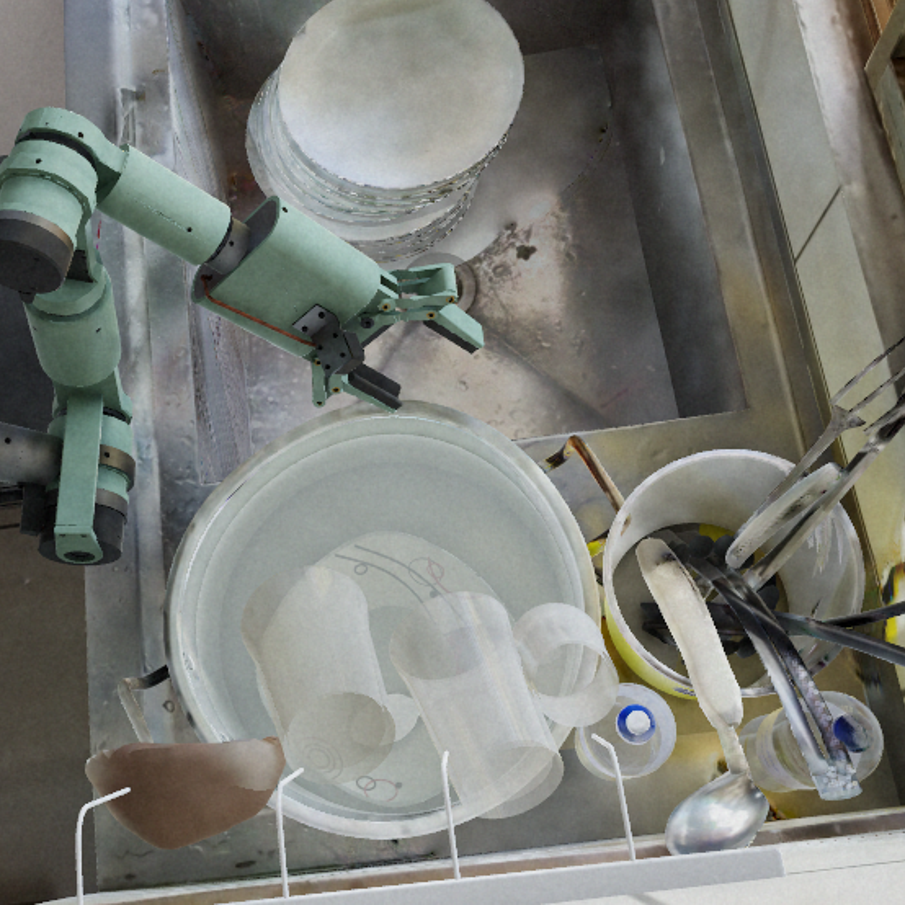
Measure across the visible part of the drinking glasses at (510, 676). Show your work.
Physical span: about 9.9 cm
Opposite edges: (468, 591), (561, 780)
Span in the image = sqrt((561 - 468)^2 + (780 - 591)^2) = 211 px
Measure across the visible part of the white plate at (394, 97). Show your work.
Physical span: about 26.9 cm
Opposite edges: (279, 83), (524, 83)
Span in the image = 524 - 279 = 245 px
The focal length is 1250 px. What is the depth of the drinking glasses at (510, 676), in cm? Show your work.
Depth = focal length * physical span / span in the image = 1250 * 9.9 / 211 = 58.6 cm
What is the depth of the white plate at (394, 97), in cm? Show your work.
Depth = focal length * physical span / span in the image = 1250 * 26.9 / 245 = 137.2 cm
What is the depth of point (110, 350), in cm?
91.8
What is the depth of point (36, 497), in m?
0.977
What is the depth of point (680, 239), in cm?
128.2
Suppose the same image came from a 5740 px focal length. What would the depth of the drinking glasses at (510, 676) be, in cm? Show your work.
Depth = focal length * physical span / span in the image = 5740 * 9.9 / 211 = 269.3 cm
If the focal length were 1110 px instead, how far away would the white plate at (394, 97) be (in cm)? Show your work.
Depth = focal length * physical span / span in the image = 1110 * 26.9 / 245 = 121.9 cm
